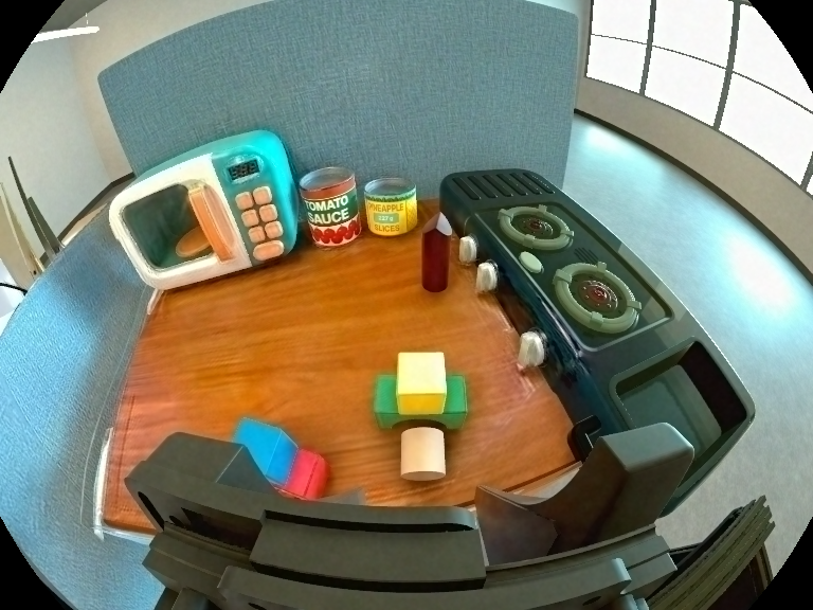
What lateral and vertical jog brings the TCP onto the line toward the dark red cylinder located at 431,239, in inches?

Shift it 0.4 inches to the right and 4.3 inches up.

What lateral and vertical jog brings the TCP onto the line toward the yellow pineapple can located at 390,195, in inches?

Shift it 1.3 inches to the left and 6.1 inches up.

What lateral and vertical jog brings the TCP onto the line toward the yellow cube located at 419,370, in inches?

Shift it 0.0 inches to the left and 1.6 inches up.

